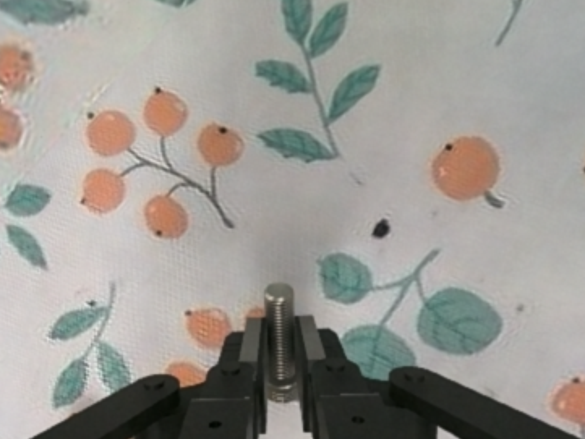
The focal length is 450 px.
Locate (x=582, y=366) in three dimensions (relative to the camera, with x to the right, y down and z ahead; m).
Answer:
(0.114, 0.060, 0.181)

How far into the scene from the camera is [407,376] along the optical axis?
0.10 m

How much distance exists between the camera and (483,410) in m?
0.09

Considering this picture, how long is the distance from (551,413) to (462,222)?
0.286 feet

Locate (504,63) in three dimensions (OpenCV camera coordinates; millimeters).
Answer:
(78, -57, 176)

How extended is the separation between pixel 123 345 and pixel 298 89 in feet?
0.47

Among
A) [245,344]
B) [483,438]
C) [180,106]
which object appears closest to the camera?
[483,438]

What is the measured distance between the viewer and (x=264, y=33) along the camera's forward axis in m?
0.19

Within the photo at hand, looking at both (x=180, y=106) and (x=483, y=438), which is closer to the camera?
(x=483, y=438)

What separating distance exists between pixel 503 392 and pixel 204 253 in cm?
14.1

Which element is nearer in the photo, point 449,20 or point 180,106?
point 449,20

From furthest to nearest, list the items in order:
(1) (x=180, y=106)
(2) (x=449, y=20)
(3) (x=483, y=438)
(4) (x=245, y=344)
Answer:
(1) (x=180, y=106), (2) (x=449, y=20), (4) (x=245, y=344), (3) (x=483, y=438)

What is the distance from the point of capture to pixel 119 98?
0.666ft

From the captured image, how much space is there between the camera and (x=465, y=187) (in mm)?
182

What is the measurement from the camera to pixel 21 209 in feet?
0.71

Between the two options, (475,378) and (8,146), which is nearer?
(475,378)

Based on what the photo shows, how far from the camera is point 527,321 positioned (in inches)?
7.20

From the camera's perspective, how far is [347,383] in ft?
0.34

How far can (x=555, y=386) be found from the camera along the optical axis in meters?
0.18

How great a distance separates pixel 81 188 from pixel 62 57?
0.198 feet

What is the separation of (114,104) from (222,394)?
15.4 cm

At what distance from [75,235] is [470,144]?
181 millimetres

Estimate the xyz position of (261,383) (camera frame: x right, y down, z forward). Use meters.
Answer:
(-0.009, 0.045, 0.118)
